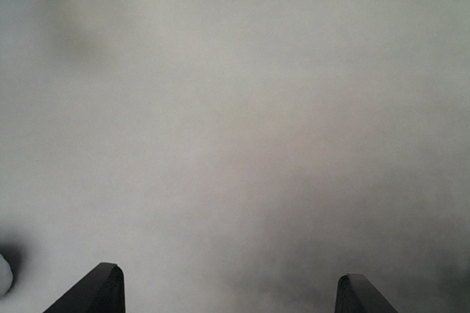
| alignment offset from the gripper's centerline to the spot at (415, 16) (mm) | right: 62 and up: 44 |
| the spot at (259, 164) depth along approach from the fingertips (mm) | 84 |
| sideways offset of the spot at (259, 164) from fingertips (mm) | right: 6 |
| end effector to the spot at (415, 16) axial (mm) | 112 |
